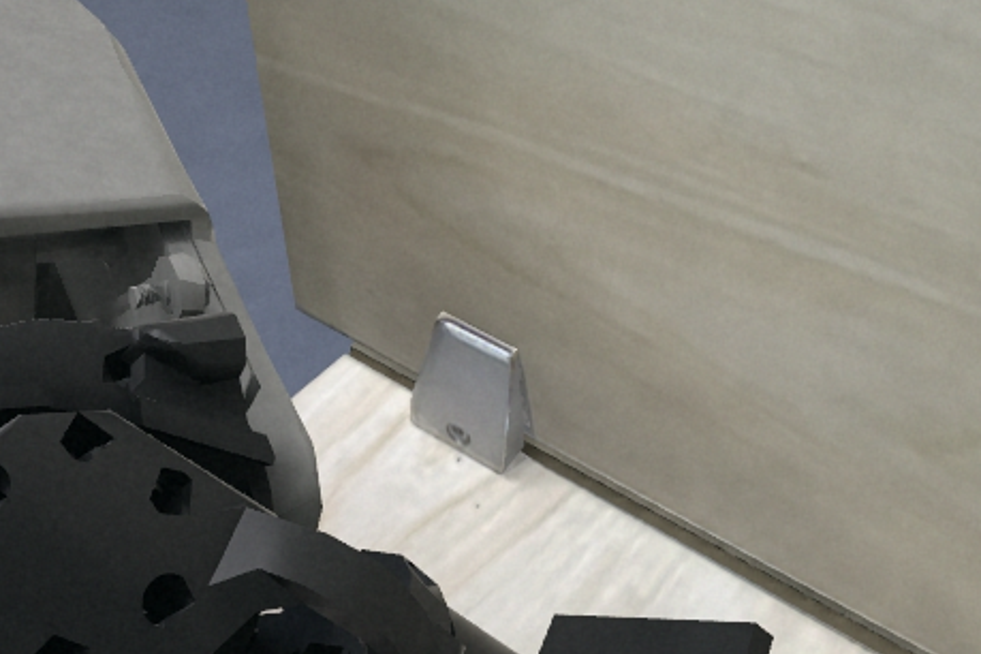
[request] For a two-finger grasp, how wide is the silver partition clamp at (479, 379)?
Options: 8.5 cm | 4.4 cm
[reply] 4.4 cm
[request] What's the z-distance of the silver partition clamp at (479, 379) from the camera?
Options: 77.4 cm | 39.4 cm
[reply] 39.4 cm
